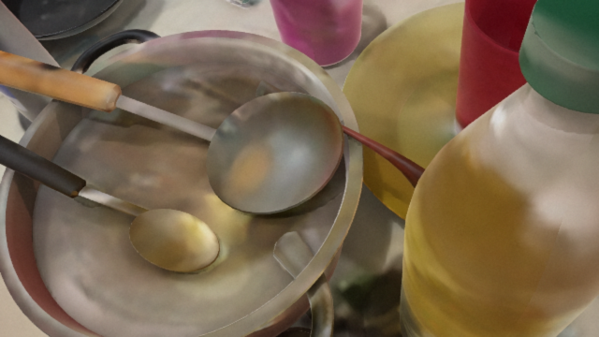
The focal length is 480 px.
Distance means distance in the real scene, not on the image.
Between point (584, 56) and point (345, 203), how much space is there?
0.567 feet

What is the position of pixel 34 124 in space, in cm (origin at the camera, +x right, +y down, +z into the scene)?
(-17.8, -2.9, 32.5)

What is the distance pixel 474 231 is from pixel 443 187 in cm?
1.9

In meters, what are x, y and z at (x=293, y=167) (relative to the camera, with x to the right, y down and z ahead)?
(-0.004, -0.001, 0.299)

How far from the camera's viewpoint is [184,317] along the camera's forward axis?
0.878ft

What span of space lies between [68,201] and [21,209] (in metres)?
0.027

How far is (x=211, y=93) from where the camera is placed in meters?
0.350

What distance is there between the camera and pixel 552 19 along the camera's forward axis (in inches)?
4.31

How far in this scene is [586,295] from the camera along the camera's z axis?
160 millimetres

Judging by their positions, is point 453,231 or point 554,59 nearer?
point 554,59

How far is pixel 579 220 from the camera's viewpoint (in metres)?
0.136

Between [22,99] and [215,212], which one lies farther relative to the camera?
[22,99]

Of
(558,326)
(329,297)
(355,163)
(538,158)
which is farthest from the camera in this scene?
(355,163)

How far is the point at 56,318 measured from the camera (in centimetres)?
25.4

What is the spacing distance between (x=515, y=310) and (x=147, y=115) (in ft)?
0.818

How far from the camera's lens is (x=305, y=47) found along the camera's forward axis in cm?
42.3

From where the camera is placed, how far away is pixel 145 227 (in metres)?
0.289
